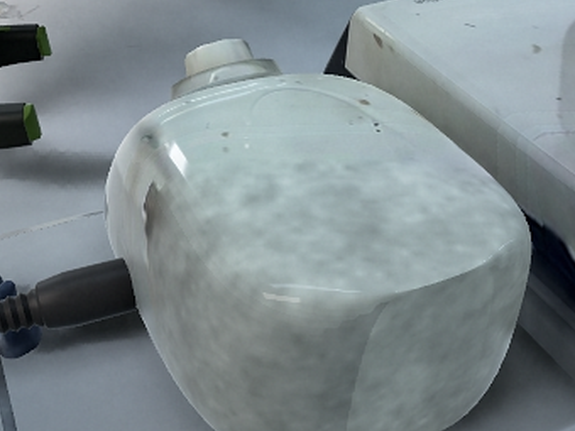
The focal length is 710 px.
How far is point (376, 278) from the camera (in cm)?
15.7
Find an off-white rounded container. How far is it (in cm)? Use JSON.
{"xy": [381, 278], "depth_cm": 15.7}
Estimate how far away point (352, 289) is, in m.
0.154
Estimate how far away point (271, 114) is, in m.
0.208
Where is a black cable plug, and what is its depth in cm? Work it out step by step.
Pixel: (54, 294)
Edge pixels: (50, 277), (62, 327)
Size in pixels = sqrt((62 - 50)**2 + (327 - 277)**2) = 51 px
Physical size ~ 1.5 cm
Depth = focal length * physical size / size in pixels = 710 * 1.5 / 51 = 20.9 cm
